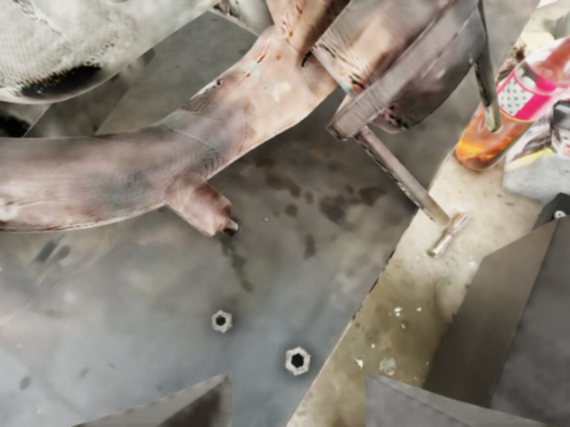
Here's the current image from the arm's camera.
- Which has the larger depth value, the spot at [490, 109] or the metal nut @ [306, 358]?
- Looking at the spot at [490, 109] and the metal nut @ [306, 358], the one further back is the spot at [490, 109].
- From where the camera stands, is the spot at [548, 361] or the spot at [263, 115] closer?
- Of the spot at [548, 361] and the spot at [263, 115], the camera is closer to the spot at [263, 115].
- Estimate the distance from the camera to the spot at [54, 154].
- From where the picture was taken, the spot at [54, 154] is about 110 mm away.
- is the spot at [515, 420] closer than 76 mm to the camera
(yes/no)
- Yes
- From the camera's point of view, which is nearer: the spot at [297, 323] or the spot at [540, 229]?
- Measured from the camera, the closer of the spot at [297, 323] and the spot at [540, 229] is the spot at [297, 323].
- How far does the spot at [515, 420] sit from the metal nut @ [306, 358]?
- Between the metal nut @ [306, 358] and the spot at [515, 420], the distance is 111 mm.
